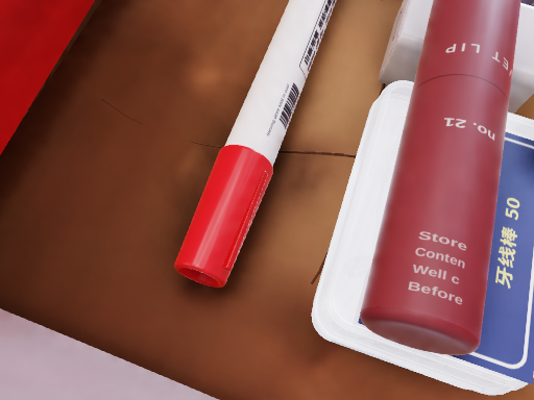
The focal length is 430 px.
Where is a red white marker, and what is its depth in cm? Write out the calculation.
Pixel: (273, 113)
Edge pixels: (265, 53), (309, 70)
Size in pixels = sqrt((309 - 265)**2 + (70 - 53)**2) = 47 px
Real size ~ 1.5 cm
Distance from the camera = focal length * real size / size in pixels = 430 * 1.5 / 47 = 13.7 cm
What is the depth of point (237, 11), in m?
0.158
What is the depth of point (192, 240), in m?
0.110
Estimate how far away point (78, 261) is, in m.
0.121
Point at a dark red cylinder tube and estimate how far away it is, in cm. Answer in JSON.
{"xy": [459, 111], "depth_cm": 9.3}
